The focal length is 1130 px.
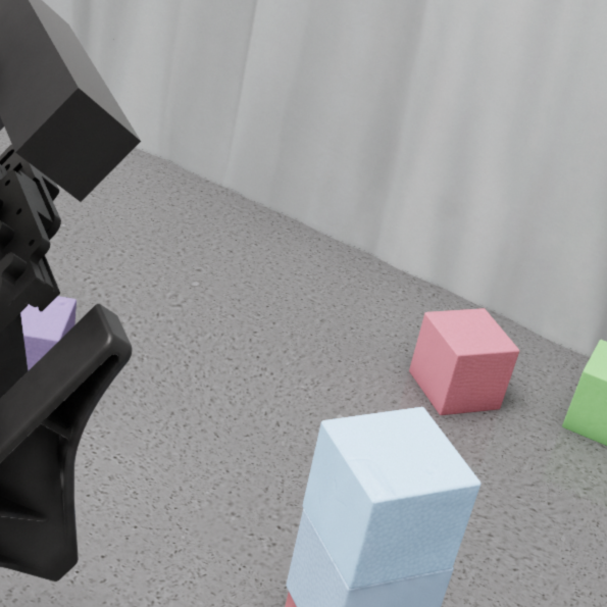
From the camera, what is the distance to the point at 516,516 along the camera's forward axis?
74.1 centimetres

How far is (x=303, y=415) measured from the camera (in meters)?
0.794

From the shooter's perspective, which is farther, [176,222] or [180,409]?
[176,222]

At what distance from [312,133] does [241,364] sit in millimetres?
258

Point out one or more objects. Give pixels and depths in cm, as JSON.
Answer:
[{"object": "blue block", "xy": [396, 488], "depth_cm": 48.9}, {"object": "red block", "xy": [486, 359], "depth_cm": 80.4}]

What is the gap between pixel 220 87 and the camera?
102.7 centimetres

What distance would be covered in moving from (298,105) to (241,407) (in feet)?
1.046

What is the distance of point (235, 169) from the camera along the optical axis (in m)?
1.056

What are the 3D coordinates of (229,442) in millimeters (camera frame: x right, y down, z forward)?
(-50, 93, 756)

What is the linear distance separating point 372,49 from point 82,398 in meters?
0.635

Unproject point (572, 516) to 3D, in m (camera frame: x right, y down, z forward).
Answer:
(0.180, 0.143, 0.751)

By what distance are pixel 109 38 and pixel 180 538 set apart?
571mm

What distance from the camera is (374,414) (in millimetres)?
531

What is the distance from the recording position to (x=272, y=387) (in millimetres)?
816

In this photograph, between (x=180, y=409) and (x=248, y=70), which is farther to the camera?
(x=248, y=70)

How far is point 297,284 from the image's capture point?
3.096ft

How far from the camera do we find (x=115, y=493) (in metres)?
0.696

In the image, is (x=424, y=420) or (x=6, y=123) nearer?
(x=6, y=123)
